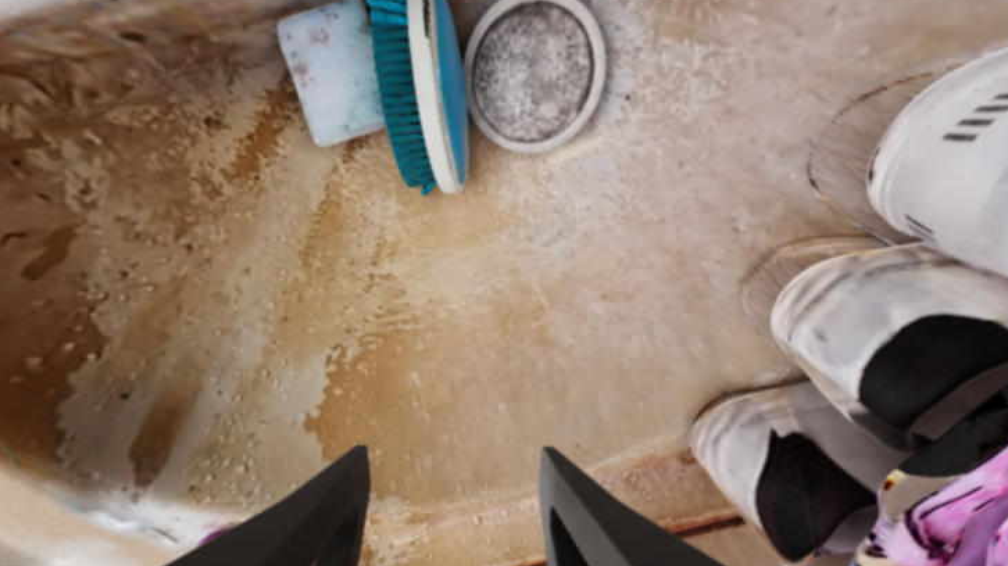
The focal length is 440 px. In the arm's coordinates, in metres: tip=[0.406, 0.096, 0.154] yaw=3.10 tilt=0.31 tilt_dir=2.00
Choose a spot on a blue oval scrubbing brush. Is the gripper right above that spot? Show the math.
Blue oval scrubbing brush: at (417, 128)
Spot straight below the gripper: (409, 153)
Error right in the image ≈ 0.005 m
Error up in the image ≈ 0.017 m
Image right, in the arm's axes = (cos(yaw), sin(yaw)) = (cos(3.10), sin(3.10)) = (-0.999, 0.042)
Image up, in the arm's axes = (-sin(yaw), cos(yaw)) = (-0.042, -0.999)
Move = error right × image right + error up × image up = 0.005 × (-0.999, 0.042) + 0.017 × (-0.042, -0.999) = (-0.006, -0.017) m
Target = tip + move = (0.406, 0.096) + (-0.006, -0.017) = (0.400, 0.079) m
Length of the move = √((-0.006)² + (-0.017)²) = 0.018 m
Lined up (within 0.02 m)? 0.018 < 0.02, so yes
